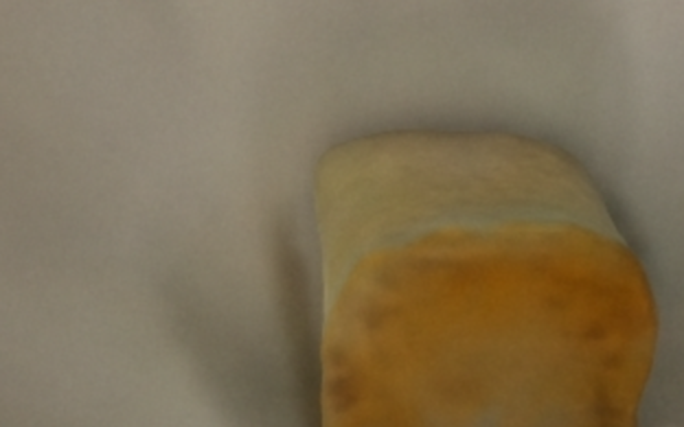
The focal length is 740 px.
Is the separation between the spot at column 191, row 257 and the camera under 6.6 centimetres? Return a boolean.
false

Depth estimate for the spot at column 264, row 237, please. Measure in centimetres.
14.5 centimetres from the camera.

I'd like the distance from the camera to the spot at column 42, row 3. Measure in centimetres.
It's 13.0 centimetres away.

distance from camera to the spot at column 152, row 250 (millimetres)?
I'd say 149 millimetres.

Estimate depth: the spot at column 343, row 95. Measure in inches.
Looks like 5.2 inches.

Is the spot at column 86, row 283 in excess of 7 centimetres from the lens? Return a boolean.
true

